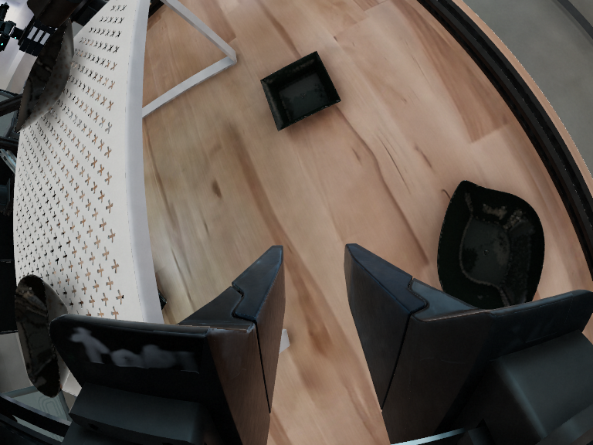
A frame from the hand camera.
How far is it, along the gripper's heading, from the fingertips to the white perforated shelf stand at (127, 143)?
around 5.2 cm
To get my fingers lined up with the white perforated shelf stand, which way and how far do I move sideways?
9.4 cm left
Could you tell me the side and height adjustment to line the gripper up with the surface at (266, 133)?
2.9 cm left, then 2.3 cm up
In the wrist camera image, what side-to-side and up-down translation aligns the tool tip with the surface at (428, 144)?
10.6 cm right, then 2.5 cm up
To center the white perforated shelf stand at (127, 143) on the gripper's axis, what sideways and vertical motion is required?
9.4 cm left, then 3.9 cm up
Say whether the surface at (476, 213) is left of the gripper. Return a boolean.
false
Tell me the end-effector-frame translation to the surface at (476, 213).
13.6 cm right, then 1.9 cm down, then 9.4 cm forward
